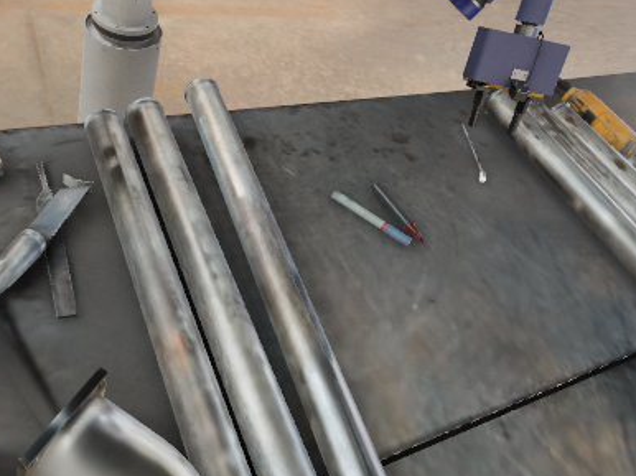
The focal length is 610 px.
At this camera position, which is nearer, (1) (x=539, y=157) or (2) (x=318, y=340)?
(2) (x=318, y=340)

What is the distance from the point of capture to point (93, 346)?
2.147ft

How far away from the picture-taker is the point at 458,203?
102.7 centimetres

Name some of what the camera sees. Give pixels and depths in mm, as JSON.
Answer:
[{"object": "steel pipe", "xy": [241, 369], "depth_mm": 641}]

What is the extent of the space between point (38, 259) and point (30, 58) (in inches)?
75.20

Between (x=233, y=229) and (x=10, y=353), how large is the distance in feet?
1.074

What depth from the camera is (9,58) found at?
2232mm

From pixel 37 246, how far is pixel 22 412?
0.629 feet

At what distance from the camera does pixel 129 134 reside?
0.884 m

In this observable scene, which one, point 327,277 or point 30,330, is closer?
point 30,330

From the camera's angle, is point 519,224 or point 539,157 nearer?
point 519,224

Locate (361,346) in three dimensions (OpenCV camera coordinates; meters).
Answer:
(0.052, 0.136, 0.778)

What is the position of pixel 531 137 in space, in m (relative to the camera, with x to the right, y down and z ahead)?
(0.380, -0.182, 1.146)

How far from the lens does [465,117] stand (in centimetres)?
120.6

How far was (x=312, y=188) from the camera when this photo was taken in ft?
3.073

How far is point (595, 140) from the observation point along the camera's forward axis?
119.0 centimetres

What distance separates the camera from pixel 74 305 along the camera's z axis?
673 mm

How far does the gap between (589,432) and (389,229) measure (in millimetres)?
359
